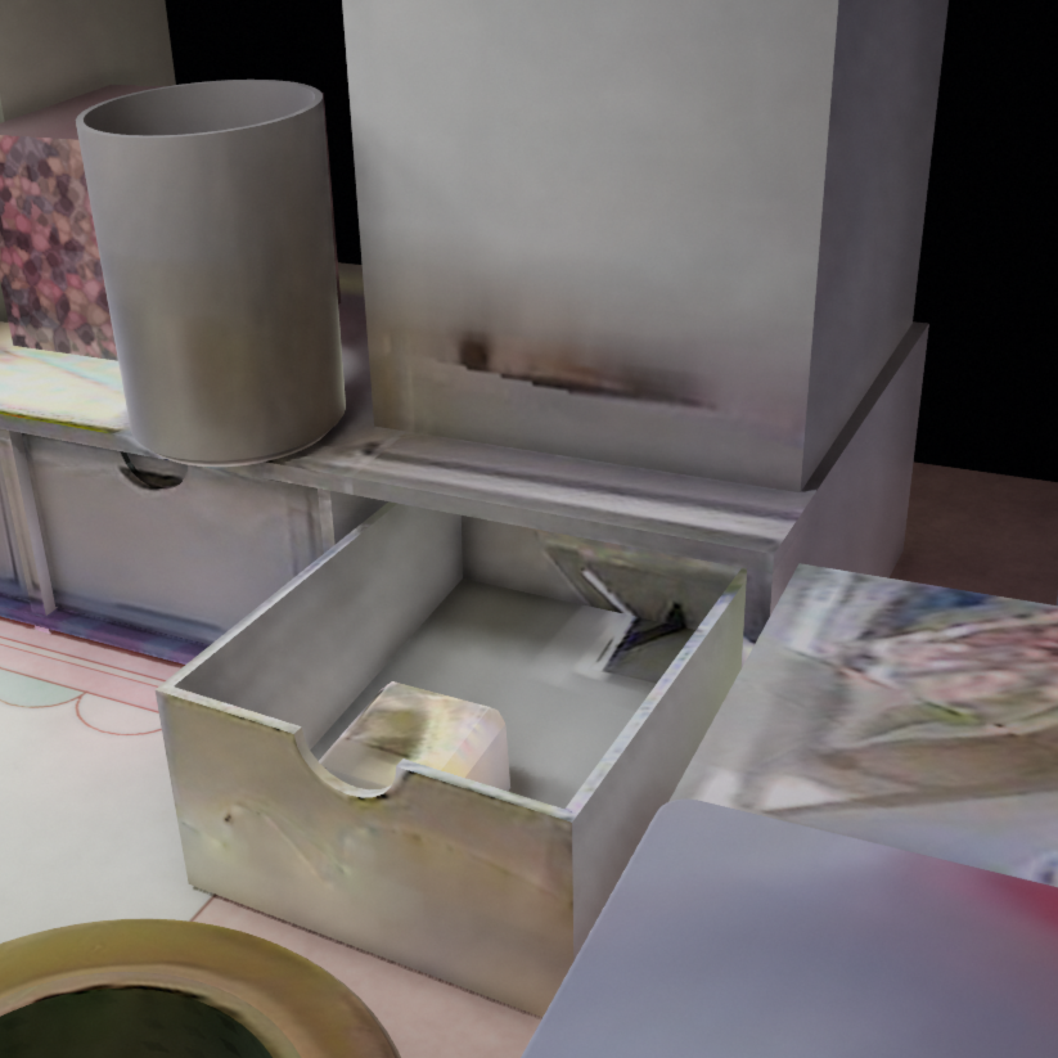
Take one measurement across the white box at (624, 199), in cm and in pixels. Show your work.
Actual size ≈ 16.1 cm
Edges: (357, 207), (926, 191)
Size in pixels = √((926 - 357)² + (207 - 191)²) = 569 px
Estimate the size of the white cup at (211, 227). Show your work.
Actual size ≈ 10.8 cm
Edges: (196, 82), (238, 465)
Size in pixels = √((238 - 196)² + (465 - 82)²) = 385 px
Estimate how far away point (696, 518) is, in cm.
36.0
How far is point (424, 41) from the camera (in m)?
0.362
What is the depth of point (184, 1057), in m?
0.295
